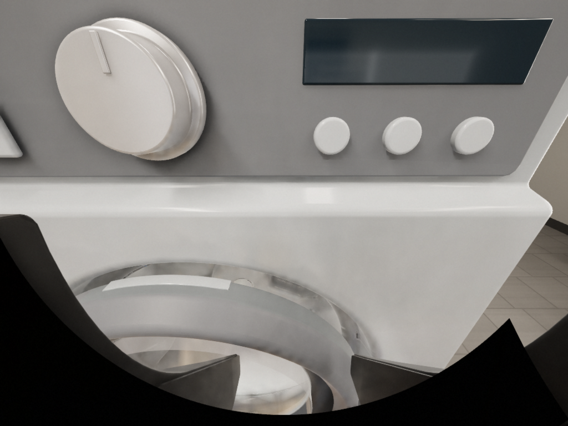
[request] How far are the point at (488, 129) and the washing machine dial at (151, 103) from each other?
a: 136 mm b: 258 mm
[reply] a
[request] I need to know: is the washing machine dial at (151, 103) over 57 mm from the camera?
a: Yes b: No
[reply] a
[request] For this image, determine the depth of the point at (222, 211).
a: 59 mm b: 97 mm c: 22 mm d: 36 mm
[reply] b
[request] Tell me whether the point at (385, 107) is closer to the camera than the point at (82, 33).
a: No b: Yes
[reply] a
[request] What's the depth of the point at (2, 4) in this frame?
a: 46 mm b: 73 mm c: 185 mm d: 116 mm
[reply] b
